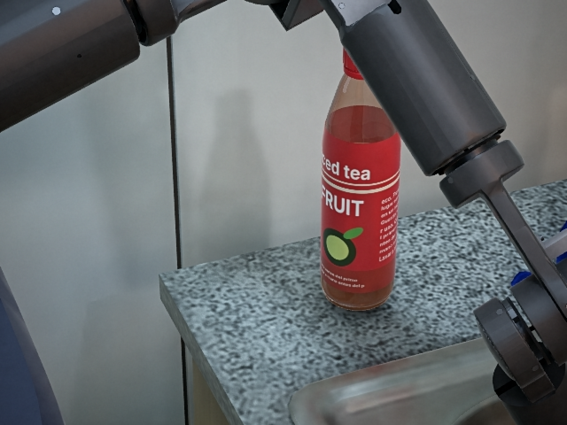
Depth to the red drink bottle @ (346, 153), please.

47.7 inches.

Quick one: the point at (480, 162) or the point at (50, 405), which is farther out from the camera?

The point at (480, 162) is the farther one.

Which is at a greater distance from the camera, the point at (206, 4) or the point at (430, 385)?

The point at (430, 385) is the more distant one.

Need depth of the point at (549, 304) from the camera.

It's 37.2 inches away.

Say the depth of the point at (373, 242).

About 49.4 inches.

